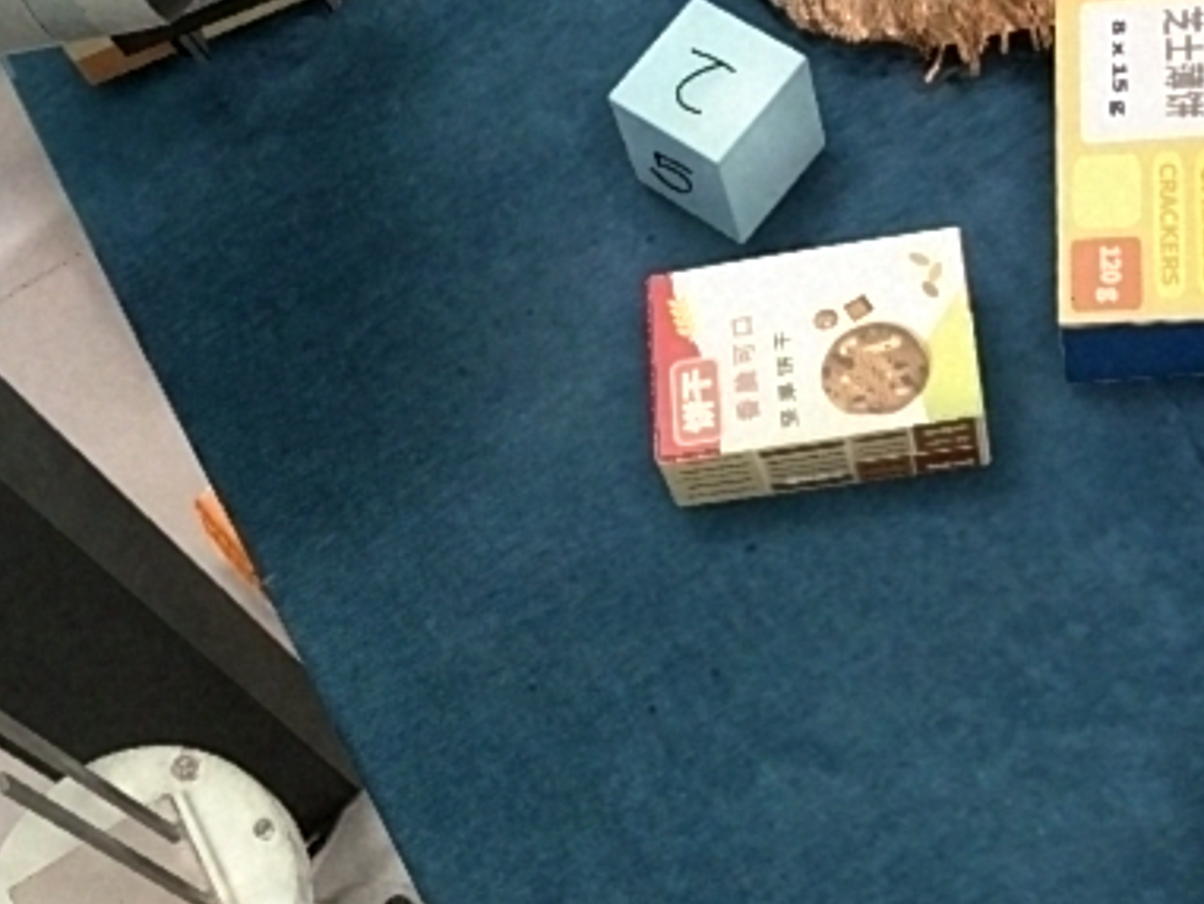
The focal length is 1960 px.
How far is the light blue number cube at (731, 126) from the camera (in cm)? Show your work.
Actual size ≈ 9.6 cm
Opposite edges: (644, 55), (796, 179)
Size in pixels = √((796 − 644)² + (179 − 55)²) = 196 px
Distance from the camera = focal length × actual size ÷ size in pixels = 1960 × 9.6 ÷ 196 = 96.0 cm
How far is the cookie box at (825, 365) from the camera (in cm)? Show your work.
Actual size ≈ 14.8 cm
Opposite edges: (654, 390), (975, 345)
Size in pixels = √((975 − 654)² + (390 − 345)²) = 324 px
Distance from the camera = focal length × actual size ÷ size in pixels = 1960 × 14.8 ÷ 324 = 89.5 cm
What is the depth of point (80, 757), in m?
1.332
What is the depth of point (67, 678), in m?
1.250
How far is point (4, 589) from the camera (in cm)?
114.7
